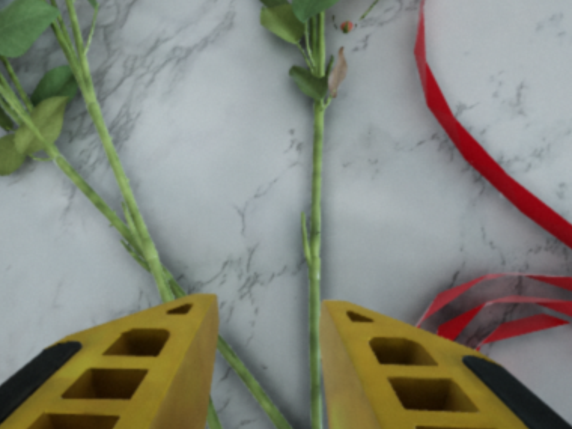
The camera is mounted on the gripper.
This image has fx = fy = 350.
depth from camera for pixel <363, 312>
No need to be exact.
About 8 cm.
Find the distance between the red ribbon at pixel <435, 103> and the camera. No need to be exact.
That's 19 cm.
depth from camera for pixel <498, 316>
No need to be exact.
17 cm.
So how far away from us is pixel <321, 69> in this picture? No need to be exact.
I'd estimate 19 cm.
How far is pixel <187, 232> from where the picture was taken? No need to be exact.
Roughly 18 cm.
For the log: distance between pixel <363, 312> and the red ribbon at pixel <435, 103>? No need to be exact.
My estimate is 14 cm.
